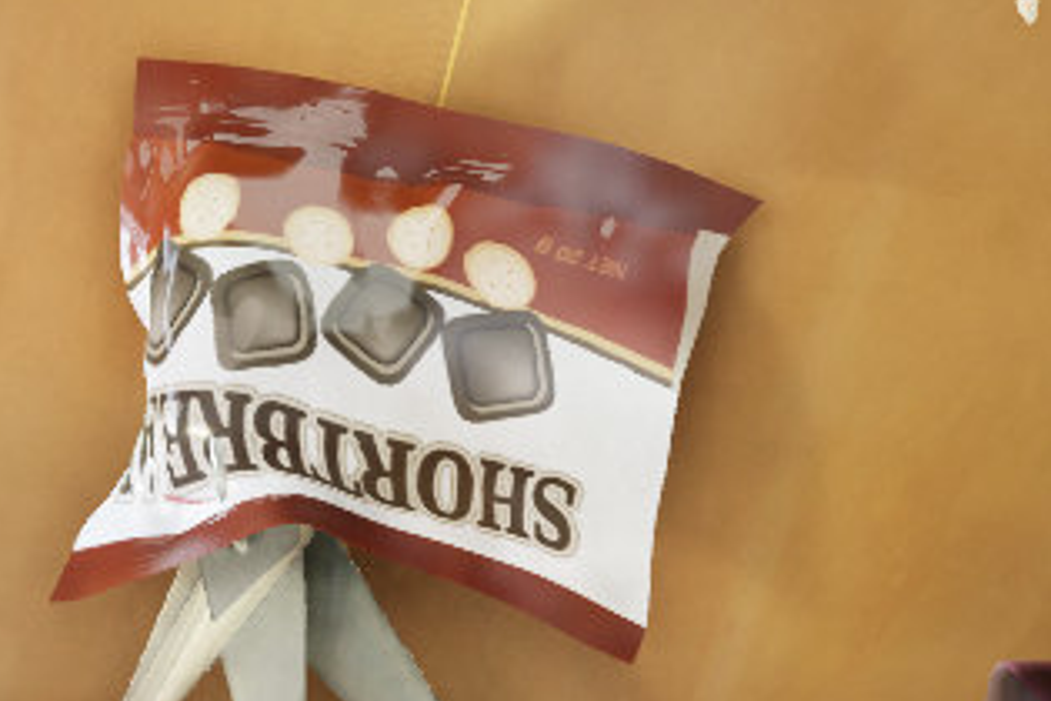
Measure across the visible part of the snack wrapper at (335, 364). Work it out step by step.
Actual span ≈ 8.0 cm
Endpoints: (147, 334), (673, 419)
Span in the image = √((673 − 147)² + (419 − 334)²) = 533 px
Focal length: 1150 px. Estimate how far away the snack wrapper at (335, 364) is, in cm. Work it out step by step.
Distance from the camera = focal length × actual span ÷ span in the image = 1150 × 8.0 ÷ 533 = 17.3 cm
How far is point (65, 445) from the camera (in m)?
0.201
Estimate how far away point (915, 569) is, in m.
0.206
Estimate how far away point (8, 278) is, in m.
0.195
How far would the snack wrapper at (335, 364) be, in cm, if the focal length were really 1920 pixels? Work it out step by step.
Distance from the camera = focal length × actual span ÷ span in the image = 1920 × 8.0 ÷ 533 = 28.8 cm
